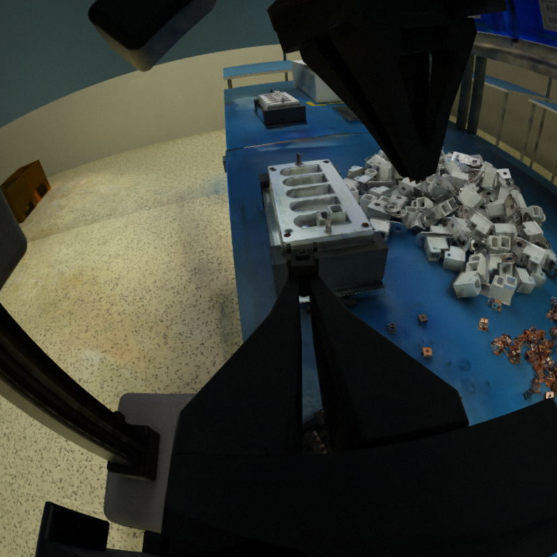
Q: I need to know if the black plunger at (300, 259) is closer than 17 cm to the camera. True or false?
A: true
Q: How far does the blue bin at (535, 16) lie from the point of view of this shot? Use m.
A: approx. 0.170 m
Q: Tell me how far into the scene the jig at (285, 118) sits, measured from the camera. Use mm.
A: approx. 661 mm
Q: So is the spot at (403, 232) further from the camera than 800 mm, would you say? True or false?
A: false
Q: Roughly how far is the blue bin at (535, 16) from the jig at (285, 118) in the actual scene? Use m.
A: approx. 0.577 m
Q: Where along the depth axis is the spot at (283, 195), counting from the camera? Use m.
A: approx. 0.303 m
